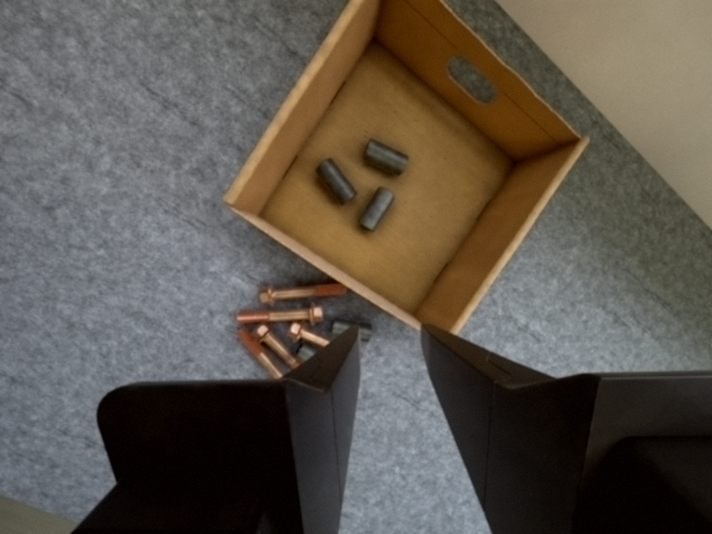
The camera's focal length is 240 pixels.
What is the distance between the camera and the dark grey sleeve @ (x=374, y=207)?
20.3 cm
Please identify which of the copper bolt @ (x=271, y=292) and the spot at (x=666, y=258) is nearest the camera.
the copper bolt @ (x=271, y=292)
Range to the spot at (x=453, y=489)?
27.6 cm
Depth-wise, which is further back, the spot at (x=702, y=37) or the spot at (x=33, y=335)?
the spot at (x=33, y=335)
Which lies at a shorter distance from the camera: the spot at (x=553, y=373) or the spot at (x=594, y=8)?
the spot at (x=594, y=8)
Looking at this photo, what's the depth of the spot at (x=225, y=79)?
19.5 cm
